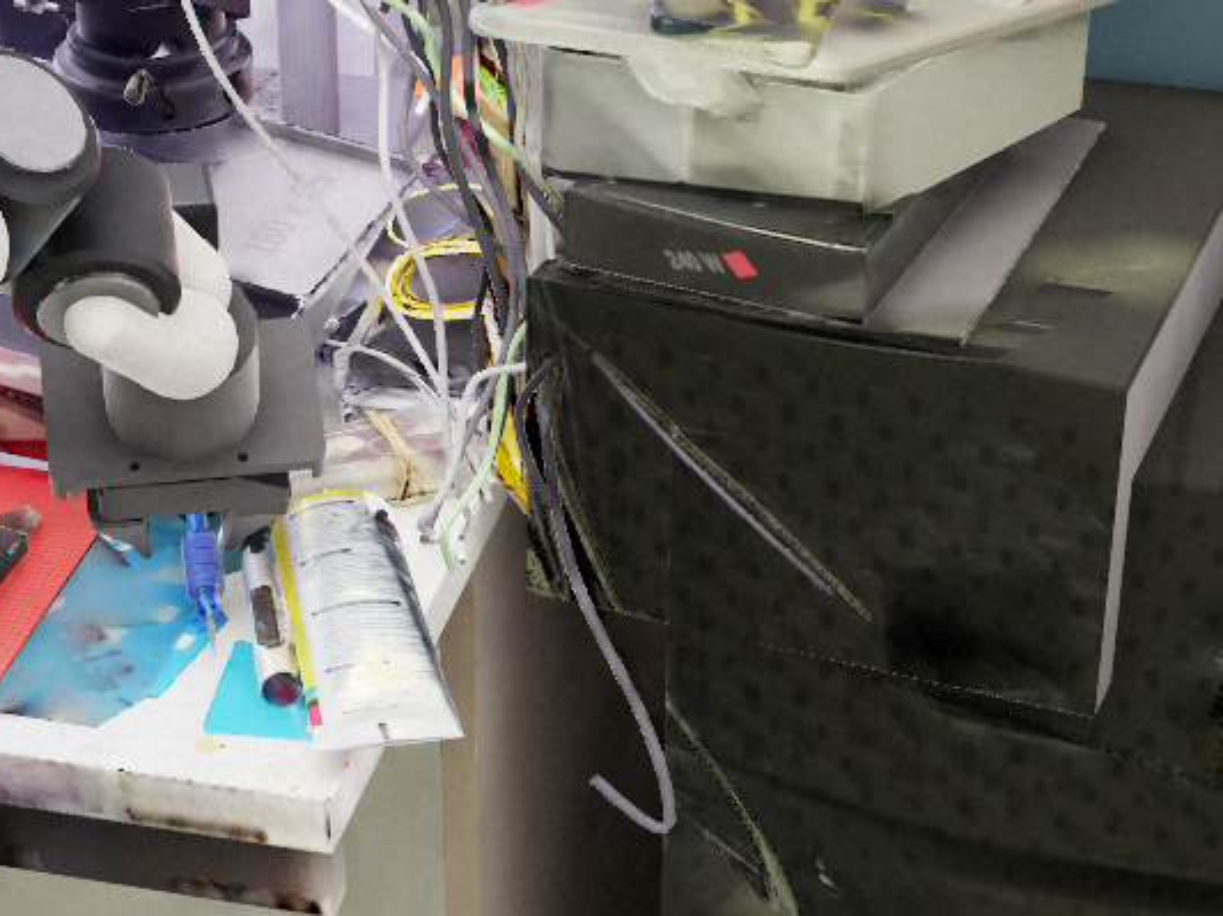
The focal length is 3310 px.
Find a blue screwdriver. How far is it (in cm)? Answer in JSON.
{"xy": [203, 556], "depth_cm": 131.6}
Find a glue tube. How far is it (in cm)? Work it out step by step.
Pixel: (356, 639)
Edge pixels: (294, 635), (421, 608)
Span in pixels = sqrt((421 - 294)^2 + (635 - 608)^2) = 130 px
True span: about 5.0 cm
Distance = focal length * true span / span in pixels = 3310 * 5.0 / 130 = 127.3 cm
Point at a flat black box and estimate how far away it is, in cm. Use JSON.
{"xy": [769, 251], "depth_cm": 125.7}
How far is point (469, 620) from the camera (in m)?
1.396
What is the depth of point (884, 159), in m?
1.257
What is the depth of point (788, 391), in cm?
128.5
